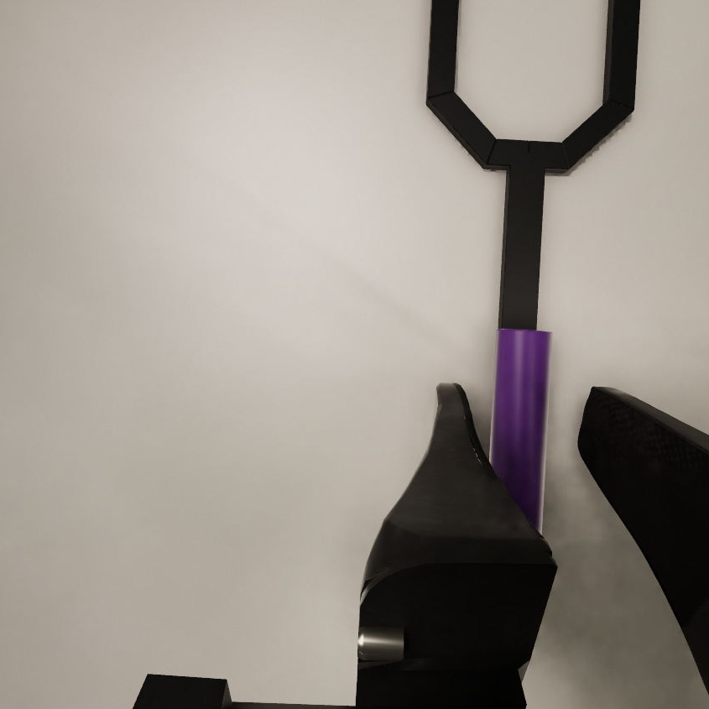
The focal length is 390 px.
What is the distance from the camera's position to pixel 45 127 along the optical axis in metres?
0.137

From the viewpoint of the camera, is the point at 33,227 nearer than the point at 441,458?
No

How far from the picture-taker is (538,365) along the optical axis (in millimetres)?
119

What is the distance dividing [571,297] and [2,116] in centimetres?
20.6

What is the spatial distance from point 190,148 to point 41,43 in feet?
0.204

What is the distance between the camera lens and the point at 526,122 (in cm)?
13.0

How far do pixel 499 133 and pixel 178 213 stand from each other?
0.376 ft

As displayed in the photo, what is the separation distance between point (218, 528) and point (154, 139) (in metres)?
0.136

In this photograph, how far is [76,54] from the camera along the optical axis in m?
0.135

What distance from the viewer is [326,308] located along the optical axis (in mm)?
137

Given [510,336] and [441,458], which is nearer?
[441,458]

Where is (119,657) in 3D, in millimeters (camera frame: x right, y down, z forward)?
(-81, 105, 147)

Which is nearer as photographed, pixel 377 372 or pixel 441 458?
pixel 441 458

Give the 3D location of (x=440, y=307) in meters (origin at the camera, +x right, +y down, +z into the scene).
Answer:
(0.030, -0.017, 0.135)

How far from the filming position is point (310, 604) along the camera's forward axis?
5.65 inches

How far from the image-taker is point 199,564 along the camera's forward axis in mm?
144

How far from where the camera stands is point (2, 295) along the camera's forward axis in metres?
0.141
